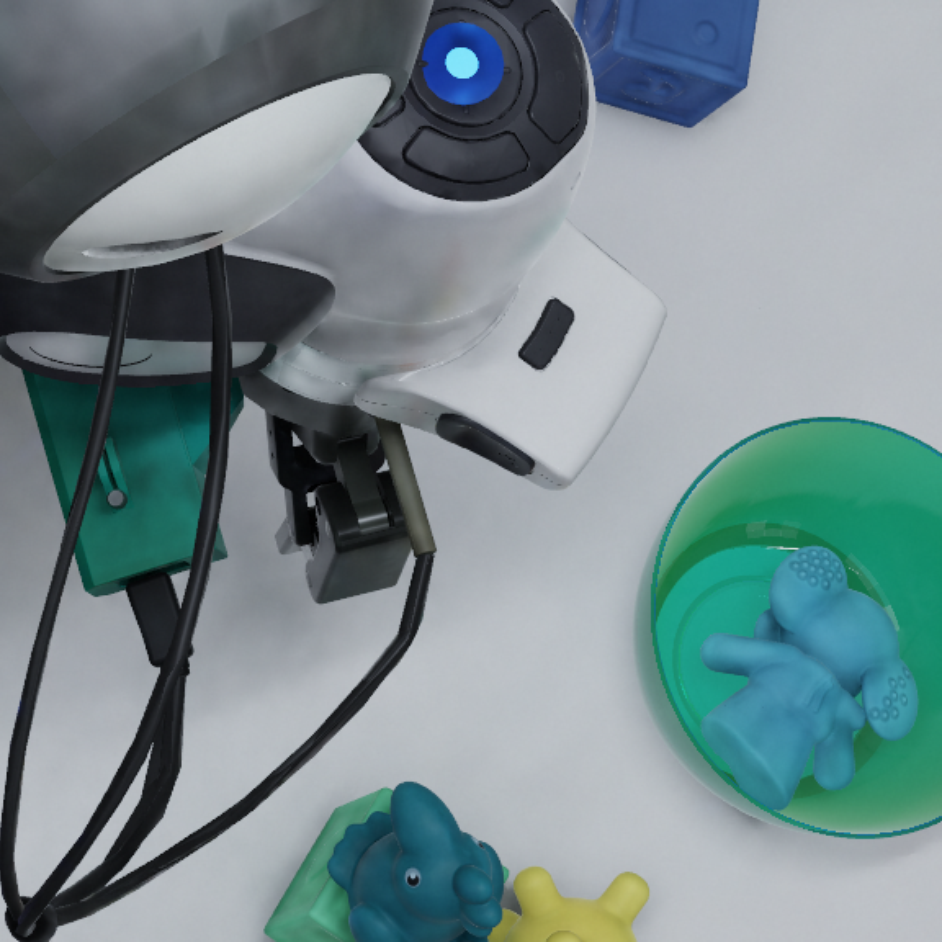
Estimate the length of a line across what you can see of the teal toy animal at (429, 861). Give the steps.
Real span ≈ 5.9 cm
Edges: (329, 861), (500, 861)
Span in pixels = 500 - 329 = 171 px
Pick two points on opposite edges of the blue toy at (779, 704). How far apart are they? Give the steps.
Real span ≈ 8.2 cm
Edges: (721, 757), (884, 611)
Span in pixels = √((884 - 721)² + (757 - 611)²) = 219 px
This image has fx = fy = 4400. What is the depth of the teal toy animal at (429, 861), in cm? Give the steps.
Depth = focal length × real span / span in pixels = 4400 × 5.9 / 171 = 151.8 cm
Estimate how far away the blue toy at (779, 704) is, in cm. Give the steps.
Depth = focal length × real span / span in pixels = 4400 × 8.2 / 219 = 164.7 cm
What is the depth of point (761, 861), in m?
1.61
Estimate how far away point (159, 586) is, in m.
1.24
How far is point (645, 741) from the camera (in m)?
1.60
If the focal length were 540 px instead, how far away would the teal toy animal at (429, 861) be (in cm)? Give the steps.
Depth = focal length × real span / span in pixels = 540 × 5.9 / 171 = 18.6 cm
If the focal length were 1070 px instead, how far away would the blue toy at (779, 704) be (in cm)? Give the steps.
Depth = focal length × real span / span in pixels = 1070 × 8.2 / 219 = 40.1 cm
